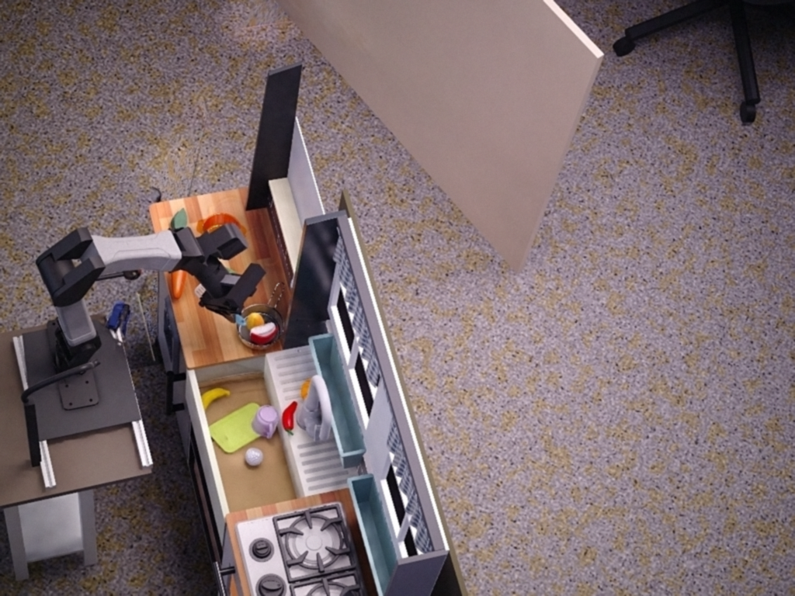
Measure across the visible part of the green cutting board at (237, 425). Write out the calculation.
Actual size ≈ 7.5 cm
Edge pixels: (230, 413), (248, 443)
Apparent size = √((248 - 230)² + (443 - 413)²) = 35 px
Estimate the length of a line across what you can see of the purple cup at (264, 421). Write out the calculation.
Actual size ≈ 6.7 cm
Edge pixels: (258, 435), (273, 406)
Apparent size = √((273 - 258)² + (435 - 406)²) = 33 px
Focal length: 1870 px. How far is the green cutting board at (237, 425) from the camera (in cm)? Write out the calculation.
Distance = focal length × actual size / apparent size = 1870 × 7.5 / 35 = 400.7 cm
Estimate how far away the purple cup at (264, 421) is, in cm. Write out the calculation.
Distance = focal length × actual size / apparent size = 1870 × 6.7 / 33 = 379.7 cm
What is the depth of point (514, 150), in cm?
425.9
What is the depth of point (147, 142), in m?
4.63
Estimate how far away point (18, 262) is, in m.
4.43
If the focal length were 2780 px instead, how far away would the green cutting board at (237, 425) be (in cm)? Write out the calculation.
Distance = focal length × actual size / apparent size = 2780 × 7.5 / 35 = 595.7 cm
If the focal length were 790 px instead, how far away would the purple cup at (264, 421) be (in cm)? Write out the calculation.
Distance = focal length × actual size / apparent size = 790 × 6.7 / 33 = 160.4 cm
